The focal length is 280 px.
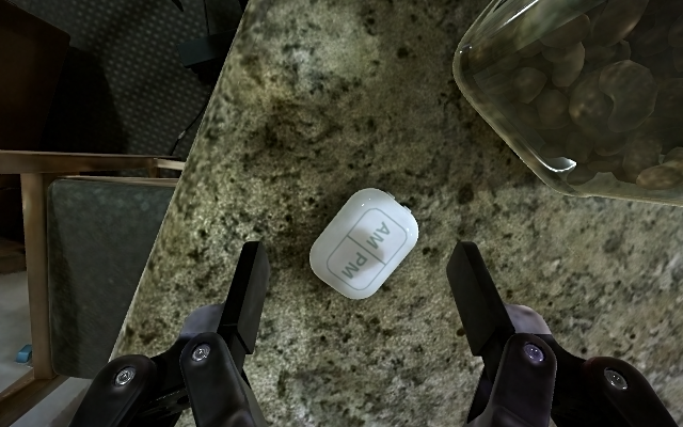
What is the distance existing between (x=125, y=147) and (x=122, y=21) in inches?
16.99

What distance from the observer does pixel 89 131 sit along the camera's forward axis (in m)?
1.023

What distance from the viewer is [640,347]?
0.200 meters

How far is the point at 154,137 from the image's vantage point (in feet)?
3.424

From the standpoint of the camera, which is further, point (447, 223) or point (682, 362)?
point (682, 362)

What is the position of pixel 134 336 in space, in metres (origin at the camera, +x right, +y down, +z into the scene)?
(-0.125, 0.075, 0.168)

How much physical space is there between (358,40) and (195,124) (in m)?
1.087

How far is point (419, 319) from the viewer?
7.13 inches

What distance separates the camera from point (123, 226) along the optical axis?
473 millimetres

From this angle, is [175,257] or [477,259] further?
[175,257]

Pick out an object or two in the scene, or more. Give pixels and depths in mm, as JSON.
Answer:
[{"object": "white pill box", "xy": [354, 265], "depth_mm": 147}]

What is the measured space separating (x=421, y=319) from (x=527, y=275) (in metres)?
0.076

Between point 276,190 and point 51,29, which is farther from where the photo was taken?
point 51,29

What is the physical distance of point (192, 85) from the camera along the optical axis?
40.26 inches

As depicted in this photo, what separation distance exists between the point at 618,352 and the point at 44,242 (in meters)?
0.798

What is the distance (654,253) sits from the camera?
18.6cm

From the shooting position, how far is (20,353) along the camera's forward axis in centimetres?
65.2

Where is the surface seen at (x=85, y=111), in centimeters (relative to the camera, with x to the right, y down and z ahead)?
(-93.1, -37.1, 101.0)
